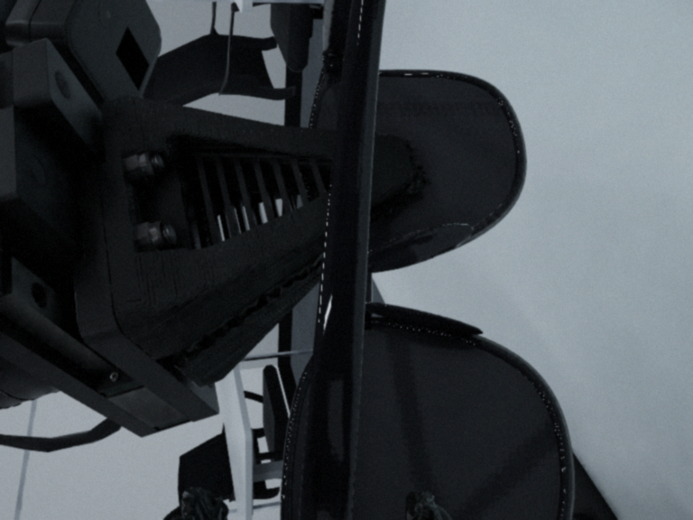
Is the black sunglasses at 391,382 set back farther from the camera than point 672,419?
no
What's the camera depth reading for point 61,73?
16 centimetres
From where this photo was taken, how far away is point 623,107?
34 centimetres
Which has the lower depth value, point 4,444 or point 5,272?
point 5,272
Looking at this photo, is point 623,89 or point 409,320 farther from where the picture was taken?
point 623,89
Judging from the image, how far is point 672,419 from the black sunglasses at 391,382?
23 centimetres
